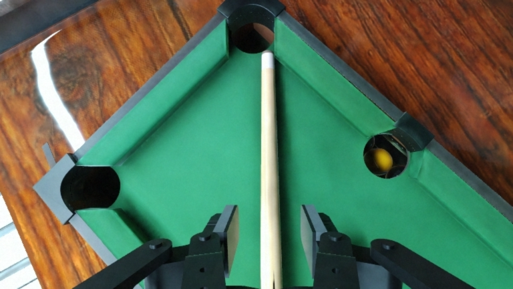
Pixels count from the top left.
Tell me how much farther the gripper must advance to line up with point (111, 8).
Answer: 0.160 m
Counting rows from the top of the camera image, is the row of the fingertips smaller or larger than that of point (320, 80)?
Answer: larger
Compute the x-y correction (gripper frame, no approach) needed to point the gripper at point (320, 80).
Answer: right by 0.038 m, then up by 0.086 m
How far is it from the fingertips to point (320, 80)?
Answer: 0.114 m
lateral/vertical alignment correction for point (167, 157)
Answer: left by 0.082 m, then up by 0.026 m
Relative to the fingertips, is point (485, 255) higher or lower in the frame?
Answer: lower
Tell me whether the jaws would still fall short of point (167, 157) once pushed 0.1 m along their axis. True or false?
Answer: false
